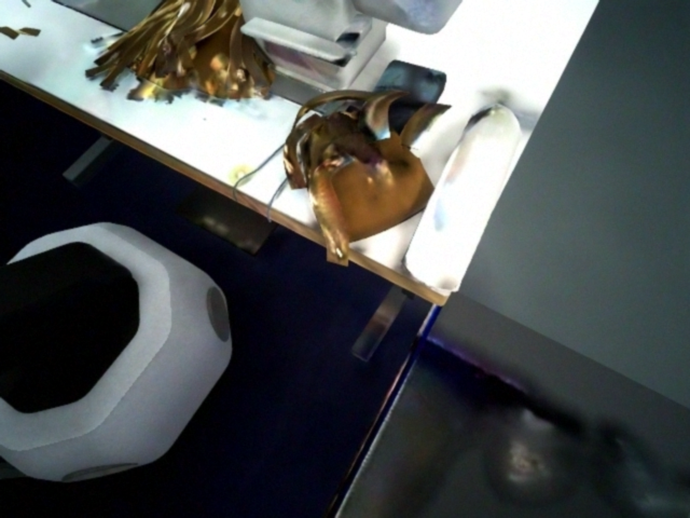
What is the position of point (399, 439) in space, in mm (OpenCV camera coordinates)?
(84, 278, 628)

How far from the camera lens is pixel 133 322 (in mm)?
828

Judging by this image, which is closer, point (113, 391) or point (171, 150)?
point (171, 150)

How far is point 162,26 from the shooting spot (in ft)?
1.76

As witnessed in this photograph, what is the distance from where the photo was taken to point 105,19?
562 millimetres

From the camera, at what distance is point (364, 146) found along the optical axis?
382mm

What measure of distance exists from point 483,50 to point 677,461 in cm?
64.9

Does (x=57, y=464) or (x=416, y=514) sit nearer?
(x=416, y=514)

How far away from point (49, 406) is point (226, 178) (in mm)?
647

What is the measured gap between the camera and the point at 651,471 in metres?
0.60

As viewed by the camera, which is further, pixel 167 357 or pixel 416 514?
pixel 167 357

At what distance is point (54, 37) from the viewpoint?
21.70 inches

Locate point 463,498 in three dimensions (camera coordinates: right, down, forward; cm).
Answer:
(17.1, 34.7, 59.3)

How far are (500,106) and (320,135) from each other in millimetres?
175

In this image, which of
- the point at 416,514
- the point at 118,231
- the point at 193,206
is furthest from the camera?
the point at 193,206

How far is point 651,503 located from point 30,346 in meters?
1.02

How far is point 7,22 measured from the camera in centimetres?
56.9

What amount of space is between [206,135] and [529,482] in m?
0.65

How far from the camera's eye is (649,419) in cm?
62.7

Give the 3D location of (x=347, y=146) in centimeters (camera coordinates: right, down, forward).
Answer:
(0.3, -10.6, 38.3)

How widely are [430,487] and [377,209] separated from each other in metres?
0.45

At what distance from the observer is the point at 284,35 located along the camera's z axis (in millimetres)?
414

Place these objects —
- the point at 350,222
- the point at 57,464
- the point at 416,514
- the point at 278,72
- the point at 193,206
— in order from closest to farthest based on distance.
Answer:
1. the point at 350,222
2. the point at 278,72
3. the point at 416,514
4. the point at 57,464
5. the point at 193,206
